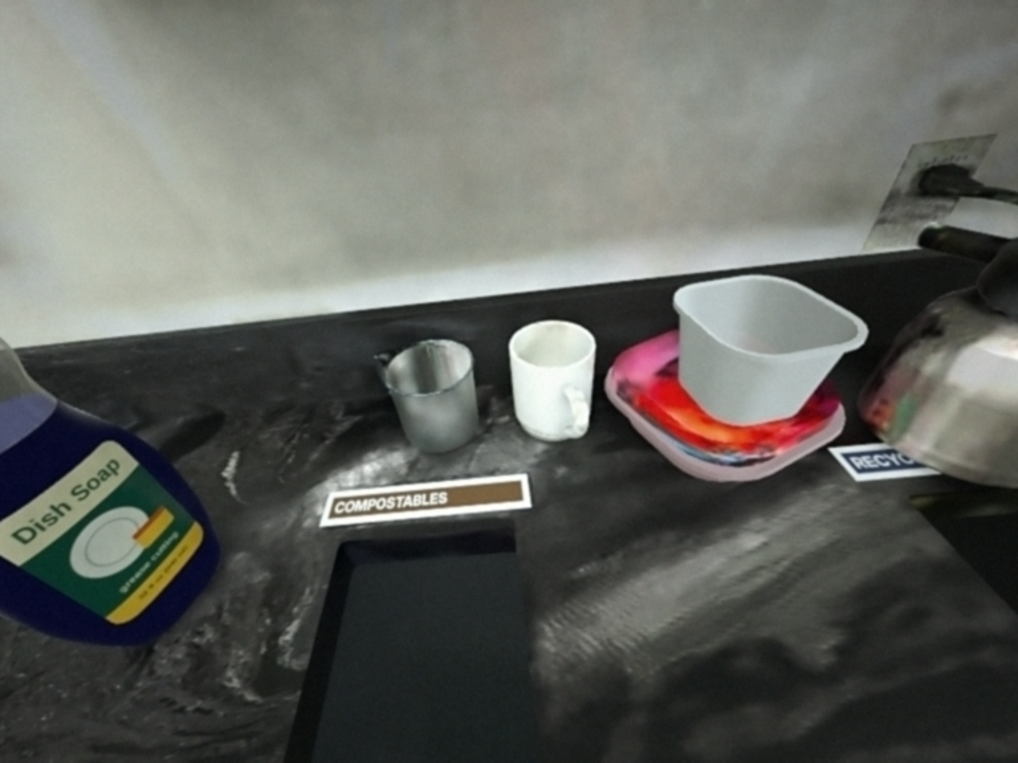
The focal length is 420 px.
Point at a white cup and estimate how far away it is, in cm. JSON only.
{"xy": [542, 383], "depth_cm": 35.4}
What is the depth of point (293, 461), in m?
0.420
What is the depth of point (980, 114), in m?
0.340
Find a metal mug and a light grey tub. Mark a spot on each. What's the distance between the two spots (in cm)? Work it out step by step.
Metal mug: pixel (435, 409), depth ≈ 36.9 cm
Light grey tub: pixel (742, 371), depth ≈ 28.9 cm
Gap across the image ≈ 22.4 cm
Depth gap = 36.9 − 28.9 = 8.0 cm
Total distance = √(gap across the image² + depth gap²) = √(22.4² + 8.0²) = 23.8 cm
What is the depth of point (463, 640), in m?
0.770
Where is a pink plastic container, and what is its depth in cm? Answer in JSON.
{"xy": [717, 473], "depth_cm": 30.8}
